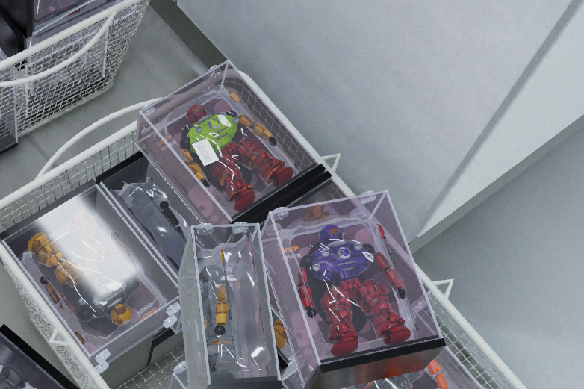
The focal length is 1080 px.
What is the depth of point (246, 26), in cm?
85.3
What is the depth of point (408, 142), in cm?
76.4
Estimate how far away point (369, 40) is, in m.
0.735
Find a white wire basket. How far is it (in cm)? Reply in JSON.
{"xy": [30, 299], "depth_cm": 79.3}
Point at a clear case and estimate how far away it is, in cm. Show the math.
Pixel: (378, 288)
Edges: (322, 201), (378, 379)
Span in the image = sqrt((378 - 322)**2 + (379 - 201)**2) = 187 px
True span ~ 12.2 cm
Distance from the camera = focal length * true span / span in the image = 1080 * 12.2 / 187 = 70.5 cm
